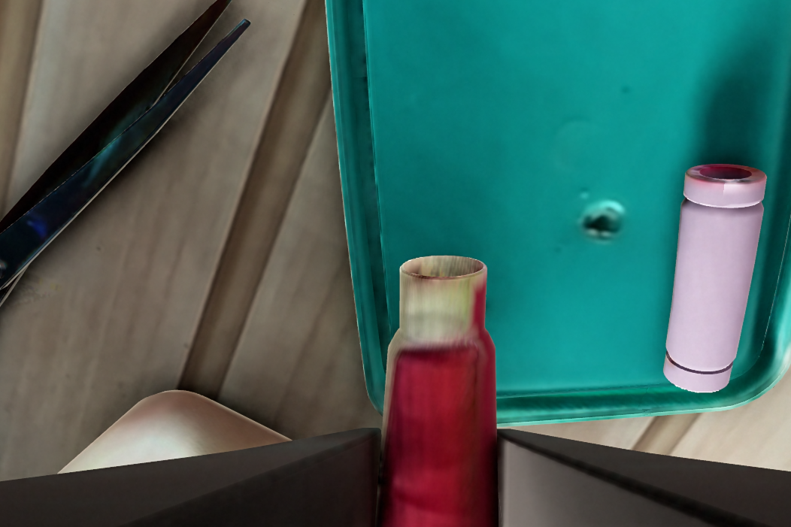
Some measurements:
Is the gripper's aim off the lilac thread spool at column 710, row 281 by no more than 2.7 centimeters? Yes or no? No.
depth of the lilac thread spool at column 710, row 281
Measure in centimetres. Use a full sentence. In this image, the depth of the lilac thread spool at column 710, row 281 is roughly 10.7 centimeters.
